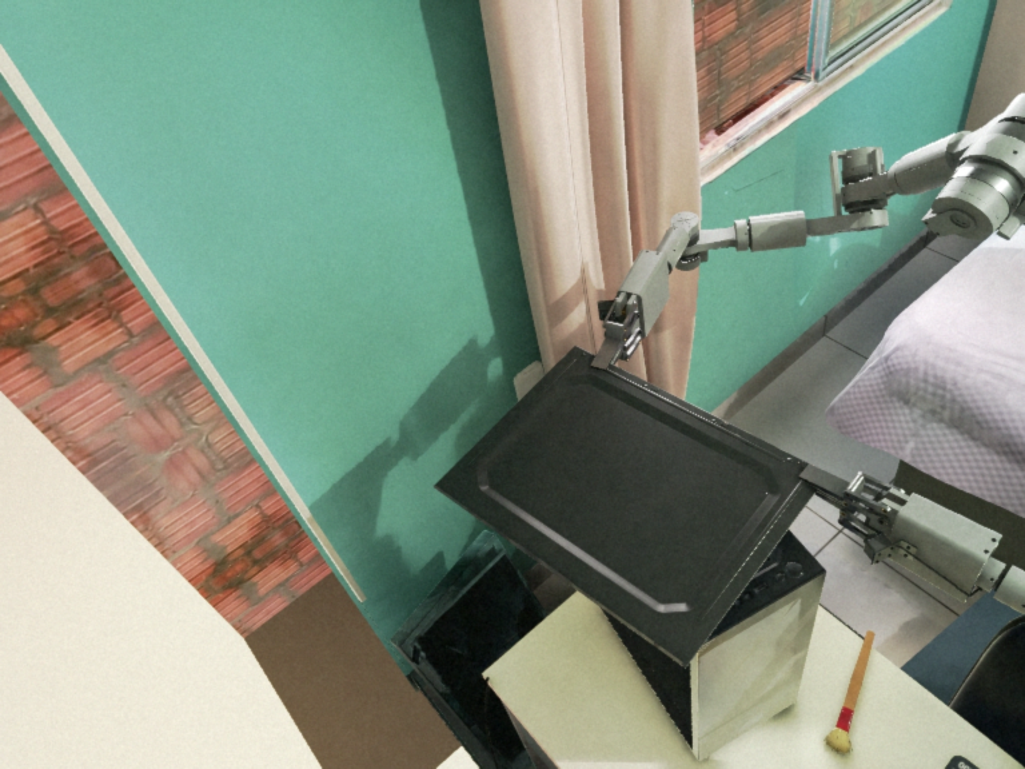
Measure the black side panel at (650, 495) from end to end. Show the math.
Real span ≈ 39.5 cm
Edge pixels: (518, 401), (756, 572)
Apparent span = √((756 - 518)² + (572 - 401)²) = 293 px
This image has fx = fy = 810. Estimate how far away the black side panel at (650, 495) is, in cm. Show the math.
Depth = focal length × real span / apparent span = 810 × 39.5 / 293 = 109.2 cm
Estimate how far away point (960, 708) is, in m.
1.242
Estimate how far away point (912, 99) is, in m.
2.265
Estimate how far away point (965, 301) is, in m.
1.790
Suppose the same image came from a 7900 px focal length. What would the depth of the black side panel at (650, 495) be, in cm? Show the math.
Depth = focal length × real span / apparent span = 7900 × 39.5 / 293 = 1065.0 cm
